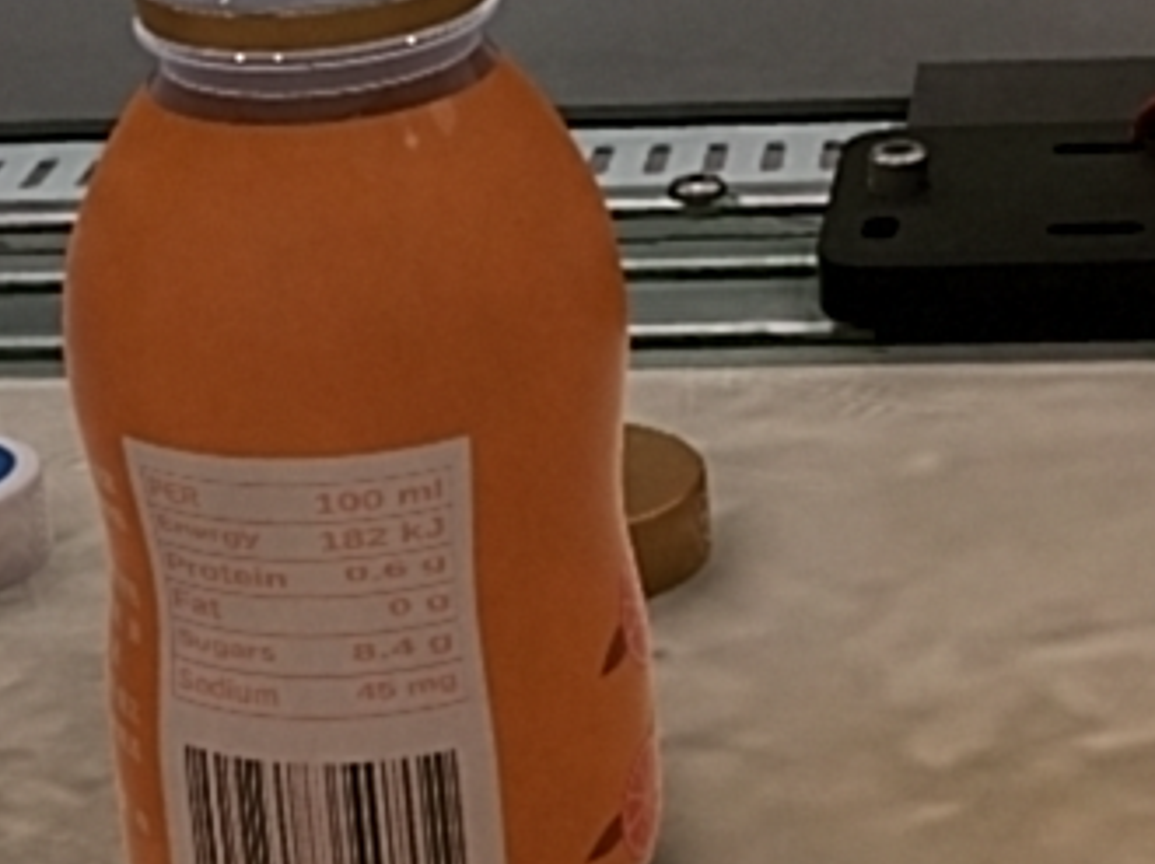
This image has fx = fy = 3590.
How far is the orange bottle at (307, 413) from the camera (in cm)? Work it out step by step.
Real size ≈ 5.9 cm
Opposite edges: (77, 429), (625, 391)
Apparent size = sqrt((625 - 77)^2 + (429 - 391)^2) = 549 px
Distance from the camera = focal length * real size / apparent size = 3590 * 5.9 / 549 = 38.6 cm
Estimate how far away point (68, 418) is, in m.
0.566
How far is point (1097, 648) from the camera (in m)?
0.465
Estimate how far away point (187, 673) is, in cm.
38.5
